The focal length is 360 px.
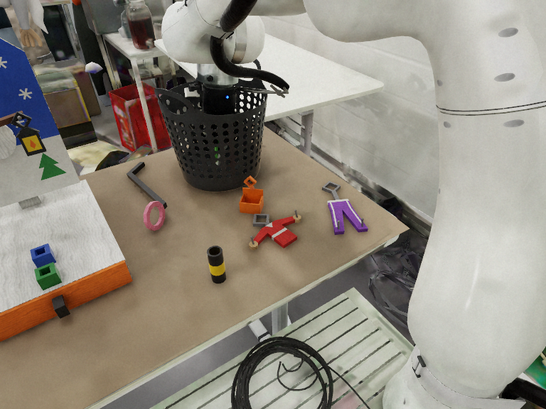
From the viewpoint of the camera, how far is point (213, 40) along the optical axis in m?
0.566

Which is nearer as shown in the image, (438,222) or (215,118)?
(438,222)

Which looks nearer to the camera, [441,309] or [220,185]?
[441,309]

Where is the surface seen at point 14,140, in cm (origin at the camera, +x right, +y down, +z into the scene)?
(-44.0, -10.9, 60.8)

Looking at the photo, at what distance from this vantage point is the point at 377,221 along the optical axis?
0.762 metres

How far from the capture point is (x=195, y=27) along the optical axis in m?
0.533

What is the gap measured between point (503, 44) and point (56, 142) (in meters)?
0.725

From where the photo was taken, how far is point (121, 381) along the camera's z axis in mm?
503

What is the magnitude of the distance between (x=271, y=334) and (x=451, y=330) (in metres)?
1.336

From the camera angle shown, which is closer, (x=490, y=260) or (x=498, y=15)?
(x=498, y=15)

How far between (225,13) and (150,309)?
0.464 metres

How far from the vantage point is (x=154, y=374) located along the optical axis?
0.521 m

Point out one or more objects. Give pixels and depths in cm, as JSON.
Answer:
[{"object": "bucket", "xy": [252, 204], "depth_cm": 77.1}, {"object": "black plastic basket", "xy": [215, 176], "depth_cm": 81.8}, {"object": "lantern", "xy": [26, 139], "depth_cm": 52.9}, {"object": "black bent stick", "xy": [156, 199], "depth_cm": 78.2}, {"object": "black yellow cylinder", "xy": [217, 274], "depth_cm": 62.1}, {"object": "purple legs", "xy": [338, 206], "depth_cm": 79.0}]

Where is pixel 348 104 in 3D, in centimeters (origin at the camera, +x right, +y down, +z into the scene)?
(48.3, -64.2, 227.8)

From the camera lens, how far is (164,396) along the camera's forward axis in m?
1.350

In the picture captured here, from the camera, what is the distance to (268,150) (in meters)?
1.006

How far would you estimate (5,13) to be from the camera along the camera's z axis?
1.837 m

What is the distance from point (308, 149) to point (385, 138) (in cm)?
77.8
